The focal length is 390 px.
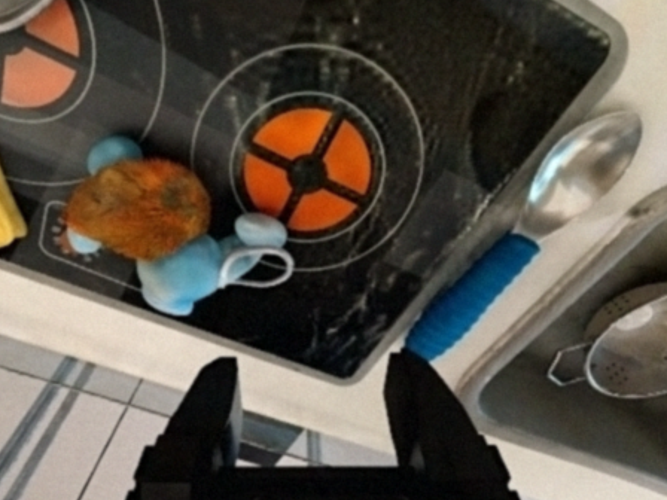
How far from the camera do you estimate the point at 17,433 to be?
468 millimetres

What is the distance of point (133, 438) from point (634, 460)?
1447 millimetres

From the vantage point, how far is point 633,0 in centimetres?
14.1

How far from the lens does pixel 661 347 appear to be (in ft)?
1.030

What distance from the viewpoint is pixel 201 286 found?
5.89 inches

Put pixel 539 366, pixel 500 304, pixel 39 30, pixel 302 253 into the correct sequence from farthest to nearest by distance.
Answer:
pixel 539 366
pixel 500 304
pixel 302 253
pixel 39 30

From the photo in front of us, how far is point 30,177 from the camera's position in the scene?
14.6cm

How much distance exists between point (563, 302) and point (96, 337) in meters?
0.235

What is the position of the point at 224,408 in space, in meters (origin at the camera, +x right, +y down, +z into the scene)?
(-0.033, 0.047, 0.112)

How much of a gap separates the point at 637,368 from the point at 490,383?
125 mm

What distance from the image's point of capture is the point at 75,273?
0.557 ft

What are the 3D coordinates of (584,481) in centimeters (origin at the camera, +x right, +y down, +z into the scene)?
(17.4, 16.3, 29.4)

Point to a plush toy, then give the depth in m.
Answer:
(112,201), 0.123 m

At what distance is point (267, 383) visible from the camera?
0.727 ft

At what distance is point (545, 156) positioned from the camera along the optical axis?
15.7 centimetres

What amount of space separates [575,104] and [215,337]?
181 mm

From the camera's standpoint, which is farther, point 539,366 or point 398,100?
point 539,366

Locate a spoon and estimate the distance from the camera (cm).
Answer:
[606,161], 16.7 cm

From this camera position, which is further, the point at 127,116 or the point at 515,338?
the point at 515,338
